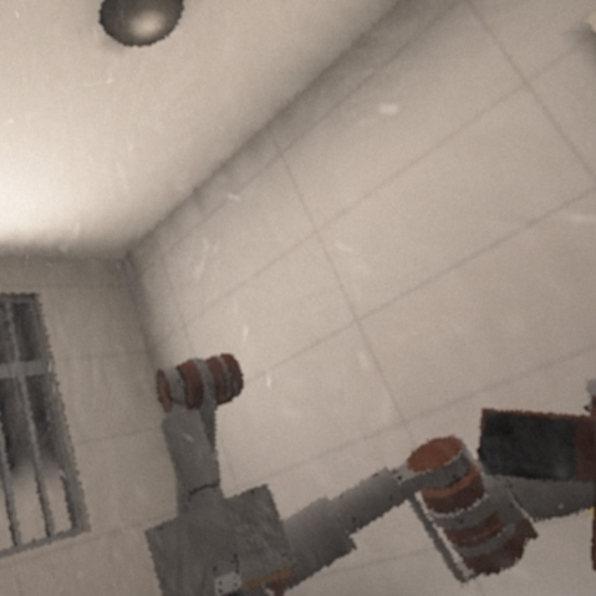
Of the surface at [59, 409] and the surface at [580, 49], nearest the camera position is the surface at [580, 49].
From where the picture was taken, the surface at [322, 194] is about 19 centimeters away.
Measured from the camera, the surface at [507, 32] is 16 centimeters away.
Weighing the surface at [156, 204] against the surface at [352, 233] for camera distance, the nearer is the surface at [352, 233].
From where the picture was taken, the surface at [249, 234] is about 21 centimeters away.
The surface at [156, 204] and the surface at [249, 234] sit about 5 centimeters from each other.
